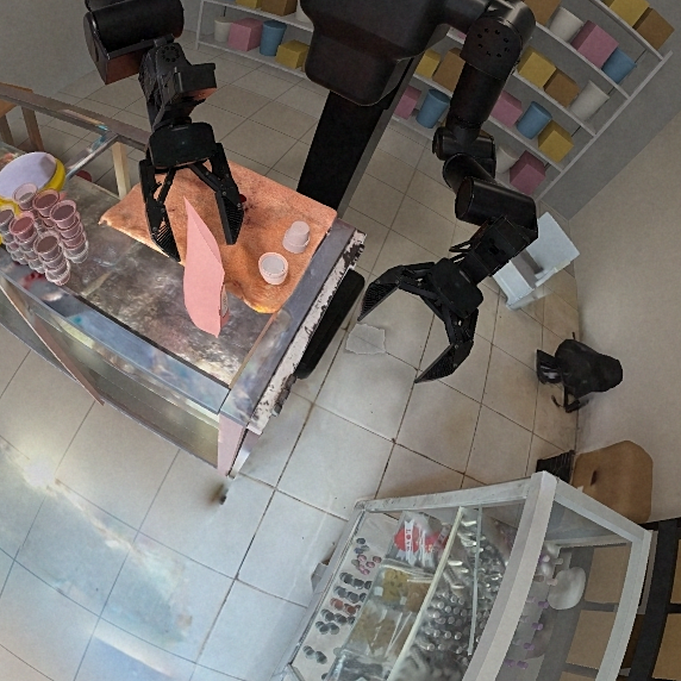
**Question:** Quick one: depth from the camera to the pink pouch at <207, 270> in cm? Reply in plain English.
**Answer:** 43.0 centimeters or so.

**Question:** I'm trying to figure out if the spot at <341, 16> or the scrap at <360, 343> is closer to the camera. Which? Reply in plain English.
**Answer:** The nearer one is the spot at <341, 16>.

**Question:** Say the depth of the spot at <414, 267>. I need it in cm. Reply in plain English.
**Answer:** Depth: 50.7 centimeters.

